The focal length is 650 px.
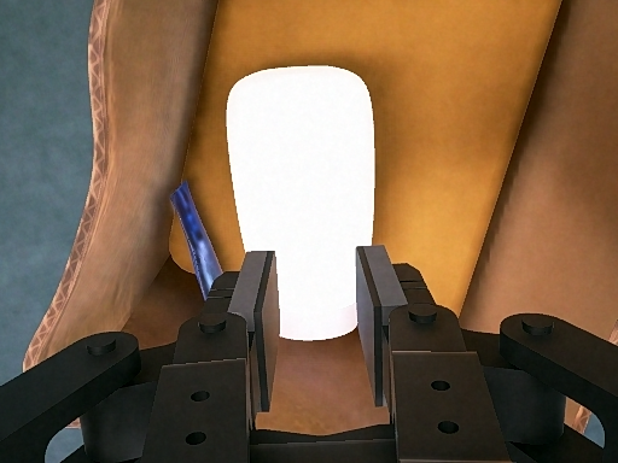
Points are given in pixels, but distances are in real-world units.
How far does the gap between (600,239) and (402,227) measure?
3.29 inches

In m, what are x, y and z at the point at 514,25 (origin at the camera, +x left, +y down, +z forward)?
(-0.072, -0.072, 0.226)

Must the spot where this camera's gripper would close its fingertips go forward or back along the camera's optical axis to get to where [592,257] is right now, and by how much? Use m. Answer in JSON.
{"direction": "forward", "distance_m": 0.030}

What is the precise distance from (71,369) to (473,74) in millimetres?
179

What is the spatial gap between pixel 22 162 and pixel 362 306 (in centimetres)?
24.1

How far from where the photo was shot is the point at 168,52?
0.199 m

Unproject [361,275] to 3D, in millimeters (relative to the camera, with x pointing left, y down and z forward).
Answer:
(-12, 10, 144)

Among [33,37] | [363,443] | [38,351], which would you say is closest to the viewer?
[363,443]

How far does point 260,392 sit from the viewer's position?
12.8 centimetres

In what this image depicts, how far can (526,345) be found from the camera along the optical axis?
104 mm

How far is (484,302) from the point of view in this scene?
0.260 metres

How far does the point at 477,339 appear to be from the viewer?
11.7 cm

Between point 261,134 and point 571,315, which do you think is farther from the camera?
point 261,134

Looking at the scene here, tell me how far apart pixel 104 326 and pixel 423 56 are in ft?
0.476

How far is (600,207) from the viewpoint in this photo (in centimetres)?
18.5

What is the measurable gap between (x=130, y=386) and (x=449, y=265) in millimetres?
172

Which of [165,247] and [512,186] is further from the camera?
[165,247]

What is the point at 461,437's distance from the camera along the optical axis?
0.075m

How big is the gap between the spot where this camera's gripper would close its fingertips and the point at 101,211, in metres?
0.060

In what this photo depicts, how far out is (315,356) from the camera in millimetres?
253

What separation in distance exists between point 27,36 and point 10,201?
3.27 inches

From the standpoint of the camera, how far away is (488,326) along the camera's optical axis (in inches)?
9.86

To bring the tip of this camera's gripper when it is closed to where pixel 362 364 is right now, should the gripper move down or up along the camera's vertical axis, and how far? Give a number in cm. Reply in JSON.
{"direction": "down", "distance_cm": 3.7}

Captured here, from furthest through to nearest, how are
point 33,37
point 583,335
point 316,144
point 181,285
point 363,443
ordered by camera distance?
point 33,37, point 181,285, point 316,144, point 583,335, point 363,443

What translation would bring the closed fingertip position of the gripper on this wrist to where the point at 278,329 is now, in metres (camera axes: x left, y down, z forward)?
(0.009, 0.008, 0.002)

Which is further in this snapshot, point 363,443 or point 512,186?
point 512,186

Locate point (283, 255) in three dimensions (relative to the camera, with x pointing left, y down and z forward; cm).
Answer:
(0.9, 0.8, 22.3)
